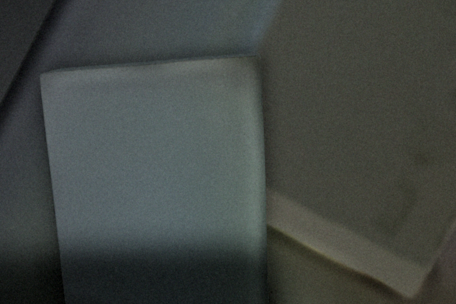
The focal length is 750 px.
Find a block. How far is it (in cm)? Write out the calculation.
Pixel: (140, 238)
Opposite edges: (53, 198), (265, 190)
Apparent span = sqrt((265 - 53)**2 + (198 - 190)**2) = 212 px
Physical span ~ 5.0 cm
Distance from the camera = focal length * physical span / apparent span = 750 * 5.0 / 212 = 17.7 cm
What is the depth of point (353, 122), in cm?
18.8
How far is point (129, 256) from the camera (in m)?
0.175
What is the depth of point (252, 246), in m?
0.174
